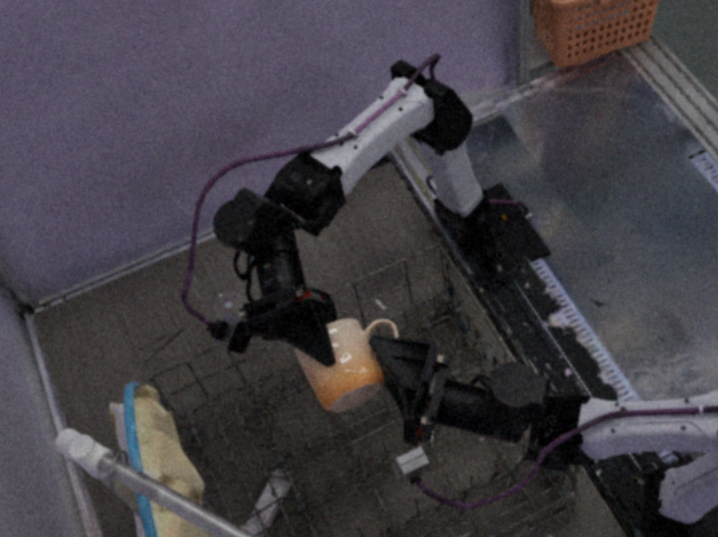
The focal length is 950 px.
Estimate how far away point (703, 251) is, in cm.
165.7
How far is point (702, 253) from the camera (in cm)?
165.6
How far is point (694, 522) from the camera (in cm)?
125.6
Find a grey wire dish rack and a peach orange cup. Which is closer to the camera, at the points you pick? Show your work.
Grey wire dish rack: pixel (187, 430), depth ≈ 150.5 cm
Peach orange cup: pixel (352, 343), depth ≈ 116.1 cm
Comparison: 116.1 < 150.5
Closer to the camera: peach orange cup
